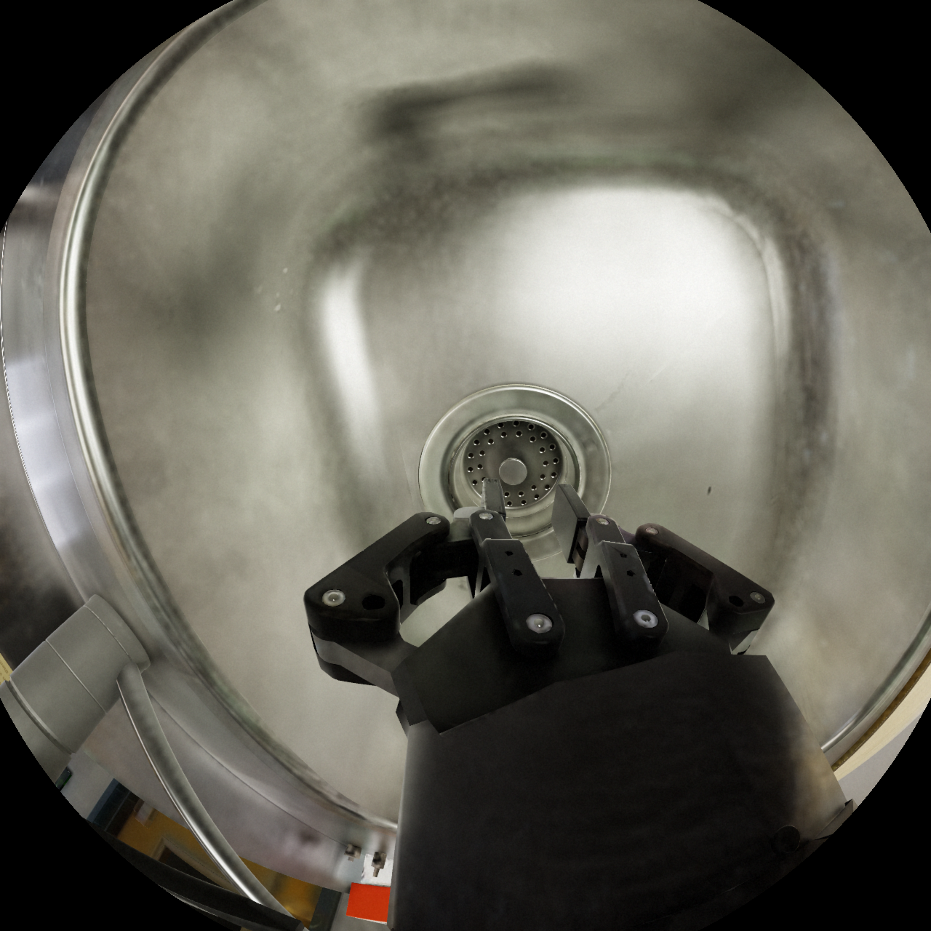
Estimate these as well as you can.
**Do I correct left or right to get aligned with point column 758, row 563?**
Right

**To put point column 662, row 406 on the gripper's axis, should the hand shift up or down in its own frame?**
Up

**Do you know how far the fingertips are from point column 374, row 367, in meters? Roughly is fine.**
0.11 m

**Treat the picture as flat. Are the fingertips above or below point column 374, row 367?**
Below

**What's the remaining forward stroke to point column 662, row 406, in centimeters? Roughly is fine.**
3 cm

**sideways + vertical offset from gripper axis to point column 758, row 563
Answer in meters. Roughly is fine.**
Right 0.20 m; down 0.07 m

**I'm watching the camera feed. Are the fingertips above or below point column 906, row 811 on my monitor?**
Above

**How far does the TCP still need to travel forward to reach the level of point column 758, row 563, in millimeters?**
23 mm

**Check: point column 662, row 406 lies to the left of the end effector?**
No

